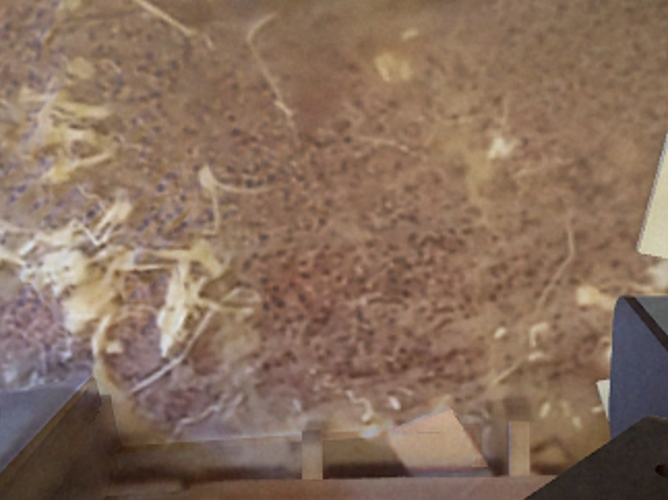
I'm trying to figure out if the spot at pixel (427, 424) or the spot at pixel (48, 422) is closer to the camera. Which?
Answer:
the spot at pixel (48, 422)
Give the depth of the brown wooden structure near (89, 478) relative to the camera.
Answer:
~120 centimeters
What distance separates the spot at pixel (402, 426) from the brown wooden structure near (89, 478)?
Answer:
~37 centimeters
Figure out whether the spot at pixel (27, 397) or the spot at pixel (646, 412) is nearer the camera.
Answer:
the spot at pixel (646, 412)
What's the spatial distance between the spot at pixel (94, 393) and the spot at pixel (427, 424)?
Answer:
~39 centimeters
